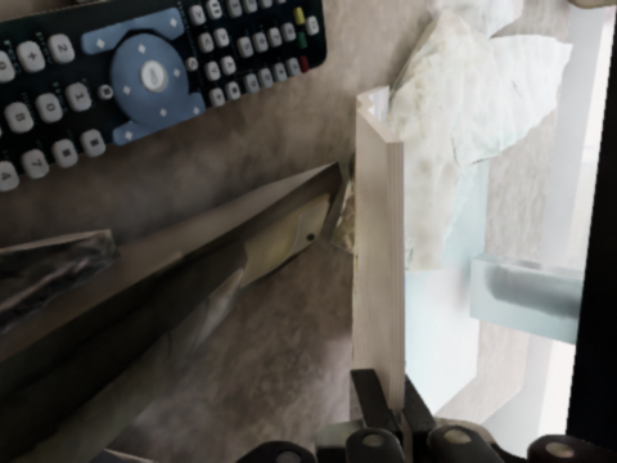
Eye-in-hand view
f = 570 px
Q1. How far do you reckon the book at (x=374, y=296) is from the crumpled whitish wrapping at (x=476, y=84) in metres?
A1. 0.274 metres

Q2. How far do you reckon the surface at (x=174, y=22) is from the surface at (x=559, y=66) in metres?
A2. 0.448 metres

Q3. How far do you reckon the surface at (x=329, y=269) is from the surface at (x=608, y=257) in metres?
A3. 0.169 metres

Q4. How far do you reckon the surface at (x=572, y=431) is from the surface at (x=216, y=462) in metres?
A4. 0.250 metres

